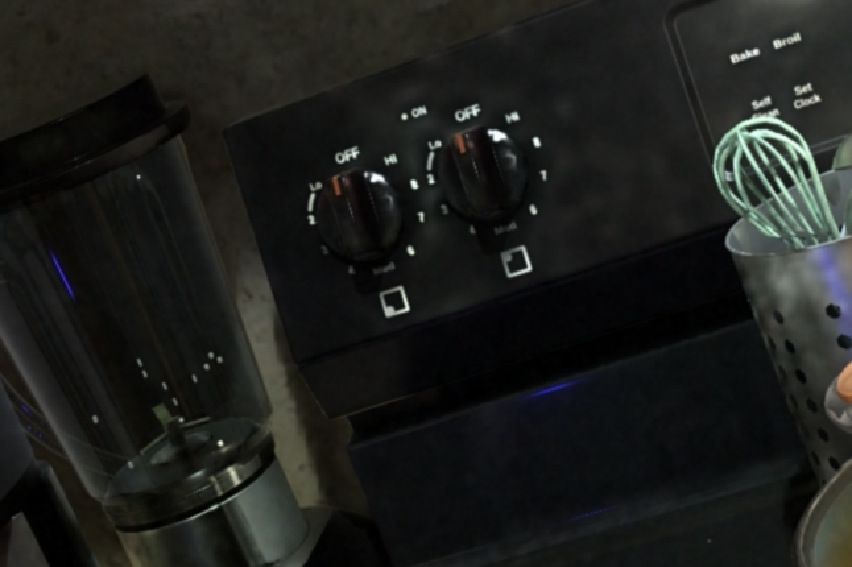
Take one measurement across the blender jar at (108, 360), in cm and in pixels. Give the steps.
Physical span ≈ 19.7 cm
Edge pixels: (52, 191), (162, 519)
Span in pixels = √((162 − 52)² + (519 − 191)²) = 346 px
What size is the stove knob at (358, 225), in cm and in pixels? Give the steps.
Physical span ≈ 5.1 cm
Edge pixels: (349, 258), (374, 170)
Span in pixels = √((374 − 349)² + (258 − 170)²) = 91 px
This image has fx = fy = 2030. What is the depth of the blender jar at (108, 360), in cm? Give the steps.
Distance from the camera = focal length × physical span ÷ span in pixels = 2030 × 19.7 ÷ 346 = 115.6 cm
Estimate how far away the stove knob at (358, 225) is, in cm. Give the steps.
Distance from the camera = focal length × physical span ÷ span in pixels = 2030 × 5.1 ÷ 91 = 113.8 cm
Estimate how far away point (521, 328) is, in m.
1.103
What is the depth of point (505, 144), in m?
1.086
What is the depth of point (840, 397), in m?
0.801
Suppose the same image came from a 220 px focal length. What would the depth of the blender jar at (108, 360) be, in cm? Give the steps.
Distance from the camera = focal length × physical span ÷ span in pixels = 220 × 19.7 ÷ 346 = 12.5 cm
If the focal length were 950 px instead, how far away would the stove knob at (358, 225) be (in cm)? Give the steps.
Distance from the camera = focal length × physical span ÷ span in pixels = 950 × 5.1 ÷ 91 = 53.2 cm
